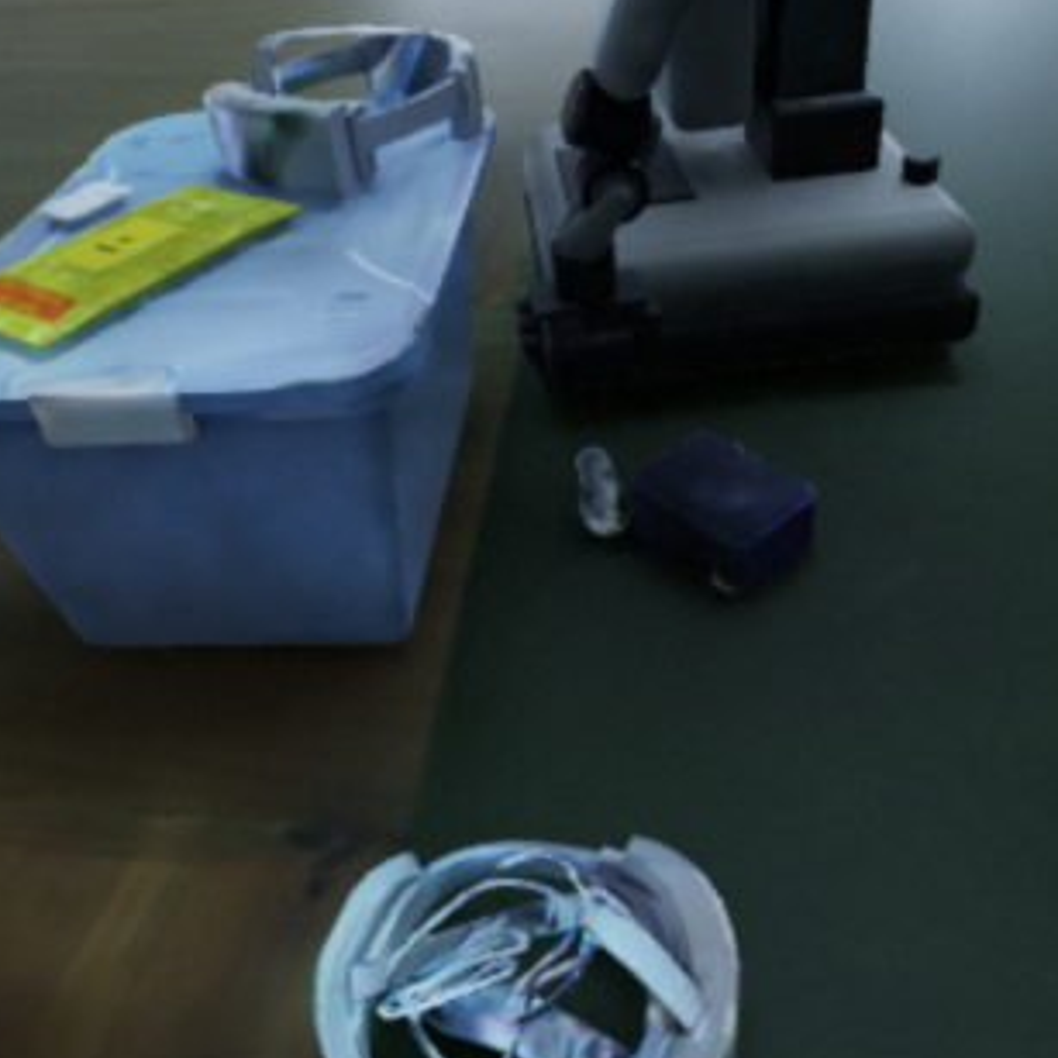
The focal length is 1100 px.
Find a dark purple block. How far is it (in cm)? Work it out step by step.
Pixel: (739, 529)
Opposite edges: (646, 465), (795, 554)
Size in the image = √((795 - 646)² + (554 - 465)²) = 174 px
True size ≈ 16.3 cm
Distance from the camera = focal length × true size / size in the image = 1100 × 16.3 / 174 = 103.0 cm
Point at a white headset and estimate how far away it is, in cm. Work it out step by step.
Pixel: (701, 994)
Opposite edges: (313, 1022), (737, 1000)
Size in the image = √((737 - 313)² + (1022 - 1000)²) = 425 px
True size ≈ 25.1 cm
Distance from the camera = focal length × true size / size in the image = 1100 × 25.1 / 425 = 65.0 cm
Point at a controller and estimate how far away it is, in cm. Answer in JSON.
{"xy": [604, 518], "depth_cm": 106.4}
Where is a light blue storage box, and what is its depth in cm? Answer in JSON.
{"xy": [373, 480], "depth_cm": 84.9}
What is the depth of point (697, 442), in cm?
108.0
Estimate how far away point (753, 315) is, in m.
1.212
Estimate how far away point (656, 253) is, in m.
1.171
